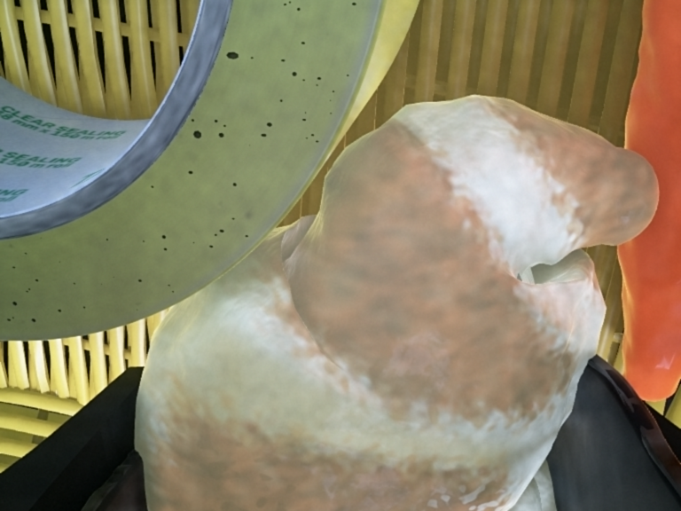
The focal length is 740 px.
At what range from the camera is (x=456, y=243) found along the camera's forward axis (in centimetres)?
7.9

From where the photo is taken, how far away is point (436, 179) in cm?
8.0

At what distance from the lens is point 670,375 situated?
11.2cm

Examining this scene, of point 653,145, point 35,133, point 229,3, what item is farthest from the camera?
point 35,133

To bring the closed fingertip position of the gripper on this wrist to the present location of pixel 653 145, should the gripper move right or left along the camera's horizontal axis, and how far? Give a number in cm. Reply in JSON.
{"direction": "right", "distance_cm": 3.6}

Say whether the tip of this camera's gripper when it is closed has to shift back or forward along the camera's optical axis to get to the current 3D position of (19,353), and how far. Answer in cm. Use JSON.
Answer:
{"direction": "forward", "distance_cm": 4.0}

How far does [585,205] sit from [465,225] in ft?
0.055

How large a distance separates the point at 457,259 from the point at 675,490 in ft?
0.099

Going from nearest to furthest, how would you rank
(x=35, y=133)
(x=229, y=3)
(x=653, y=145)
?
(x=229, y=3) < (x=653, y=145) < (x=35, y=133)

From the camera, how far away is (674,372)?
0.112 metres

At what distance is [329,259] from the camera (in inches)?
3.40

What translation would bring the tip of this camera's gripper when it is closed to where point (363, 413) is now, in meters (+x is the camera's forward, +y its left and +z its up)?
(-0.040, 0.000, 0.007)

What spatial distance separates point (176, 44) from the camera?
12.3cm

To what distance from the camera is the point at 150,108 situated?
0.425 feet

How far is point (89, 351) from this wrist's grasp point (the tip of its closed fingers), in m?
0.071

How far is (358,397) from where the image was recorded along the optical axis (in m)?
0.080

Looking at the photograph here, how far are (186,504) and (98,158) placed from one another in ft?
0.162

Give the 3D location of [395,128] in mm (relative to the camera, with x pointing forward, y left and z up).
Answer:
(87, -7, 15)

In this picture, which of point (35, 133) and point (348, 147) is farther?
point (35, 133)

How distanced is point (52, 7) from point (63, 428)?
72mm

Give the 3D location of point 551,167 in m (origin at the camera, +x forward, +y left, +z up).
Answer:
(0.084, -0.024, 0.010)

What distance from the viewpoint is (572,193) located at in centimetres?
8.5

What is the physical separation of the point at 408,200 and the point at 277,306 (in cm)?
2.0

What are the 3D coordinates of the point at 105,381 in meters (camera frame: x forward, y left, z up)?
(0.159, 0.051, -0.027)

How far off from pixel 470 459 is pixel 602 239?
0.104 ft

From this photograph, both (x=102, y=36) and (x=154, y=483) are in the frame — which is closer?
(x=154, y=483)

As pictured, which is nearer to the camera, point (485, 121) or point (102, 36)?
point (485, 121)
